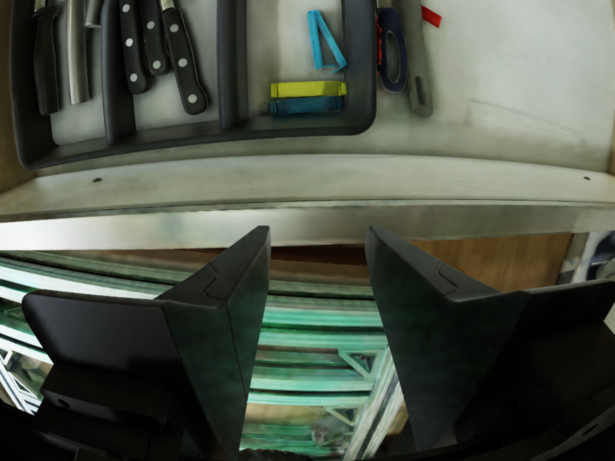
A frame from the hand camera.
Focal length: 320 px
Is the dark blue clip at pixel (x=319, y=106) more distant from the camera than 40 cm? (Y/N) -> N
Is the grey spatula at pixel (x=413, y=36) more distant from the camera than 10 cm? (Y/N) -> Y
Is the point at (x=405, y=378) more distant from the camera than 4.4 cm? (Y/N) -> Y
Is the utensils at pixel (x=194, y=106) more distant from the camera than 10 cm? (Y/N) -> Y
